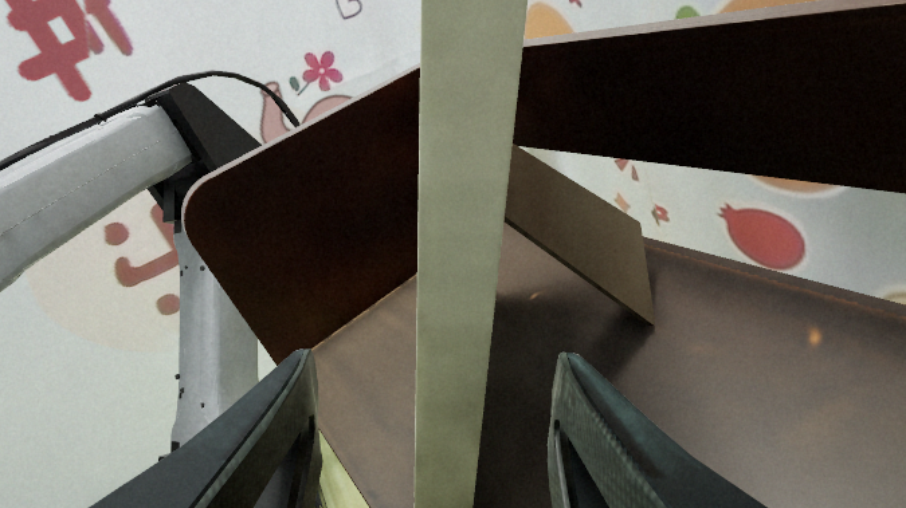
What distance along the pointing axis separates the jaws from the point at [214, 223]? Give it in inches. about 6.6in
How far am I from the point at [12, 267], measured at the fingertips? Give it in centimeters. about 31.2cm
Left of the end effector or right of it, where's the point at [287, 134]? left
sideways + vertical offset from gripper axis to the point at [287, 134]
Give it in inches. left 3.3in and down 0.8in
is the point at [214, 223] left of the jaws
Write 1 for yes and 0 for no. 1
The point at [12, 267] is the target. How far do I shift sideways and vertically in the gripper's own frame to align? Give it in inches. left 9.6in and down 3.5in
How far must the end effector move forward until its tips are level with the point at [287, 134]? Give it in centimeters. about 20.6cm
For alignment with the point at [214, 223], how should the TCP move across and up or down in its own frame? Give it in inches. left 4.6in and down 2.2in
